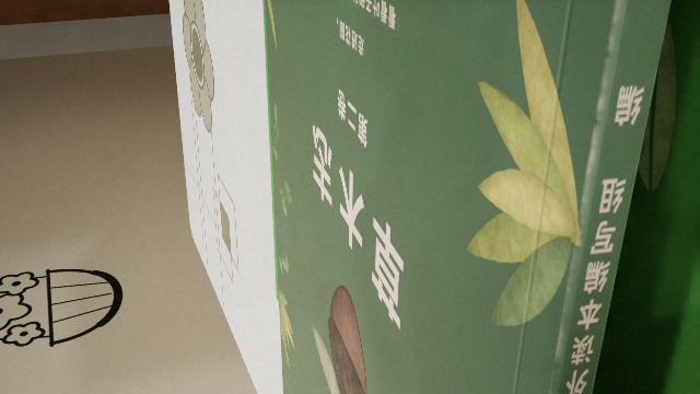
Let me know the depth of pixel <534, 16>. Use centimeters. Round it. Depth: 8 cm.
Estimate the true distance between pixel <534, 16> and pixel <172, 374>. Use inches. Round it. They're about 71 in apart.
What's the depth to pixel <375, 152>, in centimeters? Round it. I'd say 14 cm.
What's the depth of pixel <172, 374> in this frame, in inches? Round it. Maybe 69 in.
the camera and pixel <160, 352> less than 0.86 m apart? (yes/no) No.
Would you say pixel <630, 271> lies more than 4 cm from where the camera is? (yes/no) Yes.
